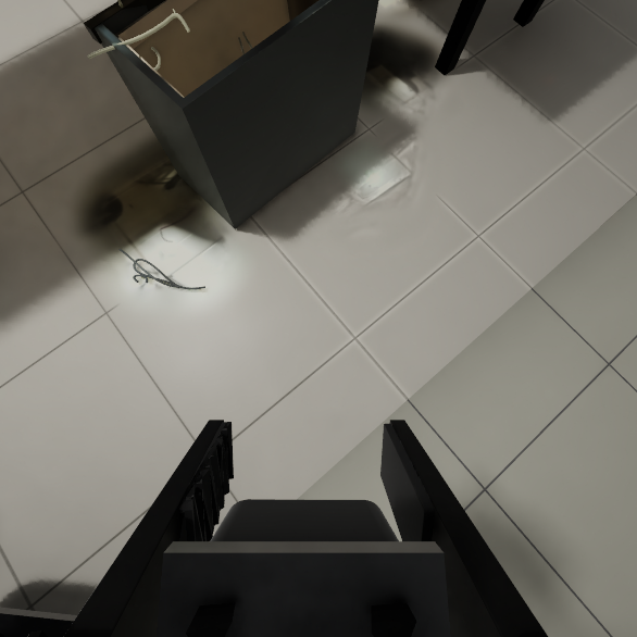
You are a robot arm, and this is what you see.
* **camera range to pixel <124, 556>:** 6 centimetres
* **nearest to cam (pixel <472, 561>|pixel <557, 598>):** pixel <472, 561>
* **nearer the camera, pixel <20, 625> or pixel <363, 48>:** pixel <20, 625>
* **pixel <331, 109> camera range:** 64 centimetres
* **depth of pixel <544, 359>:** 66 centimetres
